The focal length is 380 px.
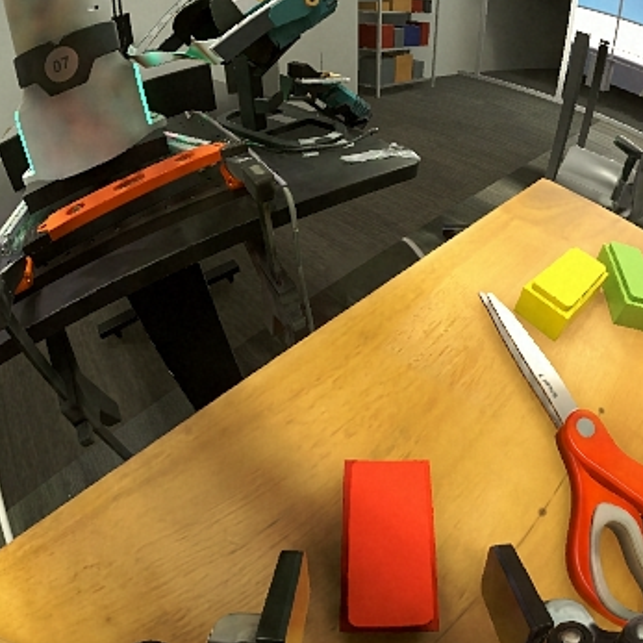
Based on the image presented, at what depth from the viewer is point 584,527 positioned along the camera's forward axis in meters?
0.109

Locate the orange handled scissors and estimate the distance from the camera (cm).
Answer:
[630, 493], 11.0 cm

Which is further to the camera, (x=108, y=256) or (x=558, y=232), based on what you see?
(x=108, y=256)

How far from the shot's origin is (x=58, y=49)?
224 mm

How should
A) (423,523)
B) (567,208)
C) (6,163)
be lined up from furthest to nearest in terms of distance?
(6,163) → (567,208) → (423,523)

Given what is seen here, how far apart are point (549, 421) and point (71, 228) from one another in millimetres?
366

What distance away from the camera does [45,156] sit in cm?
29.5

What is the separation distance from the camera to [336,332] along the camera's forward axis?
20.1 cm

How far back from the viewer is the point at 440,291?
21.6 centimetres

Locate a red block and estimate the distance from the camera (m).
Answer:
(404, 599), 0.093 m

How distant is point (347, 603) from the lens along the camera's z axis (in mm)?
98

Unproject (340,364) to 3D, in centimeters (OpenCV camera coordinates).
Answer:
(0.9, 2.1, 18.7)

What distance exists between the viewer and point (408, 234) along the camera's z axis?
171.9 centimetres

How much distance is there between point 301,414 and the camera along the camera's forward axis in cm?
17.0

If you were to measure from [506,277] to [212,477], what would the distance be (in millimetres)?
204

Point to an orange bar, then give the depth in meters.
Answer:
(47, 232), 0.259 meters

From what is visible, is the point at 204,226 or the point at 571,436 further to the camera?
the point at 204,226

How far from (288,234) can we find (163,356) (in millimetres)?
1410

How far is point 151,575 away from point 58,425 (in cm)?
138.1

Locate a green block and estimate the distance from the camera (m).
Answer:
(638, 295), 0.168 m

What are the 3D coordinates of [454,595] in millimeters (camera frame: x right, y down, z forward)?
(46, 103, 109)

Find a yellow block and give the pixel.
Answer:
(566,288)
